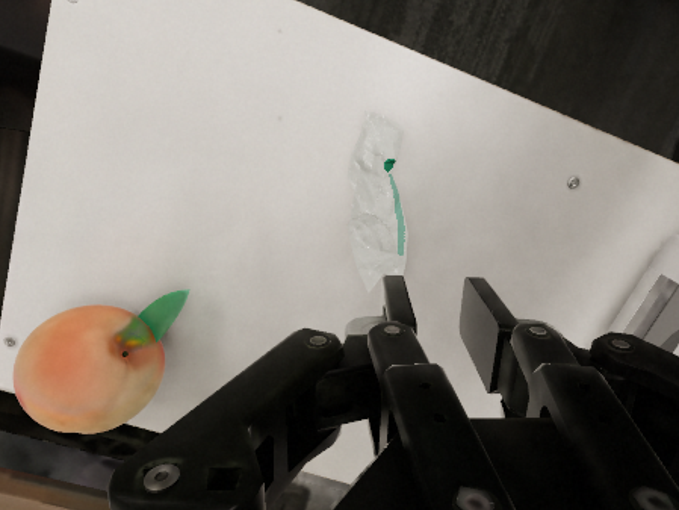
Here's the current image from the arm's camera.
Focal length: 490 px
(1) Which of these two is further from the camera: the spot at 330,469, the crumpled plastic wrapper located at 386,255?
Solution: spot at 330,469
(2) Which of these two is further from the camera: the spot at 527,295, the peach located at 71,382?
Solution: spot at 527,295
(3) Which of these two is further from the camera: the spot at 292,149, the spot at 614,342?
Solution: spot at 292,149
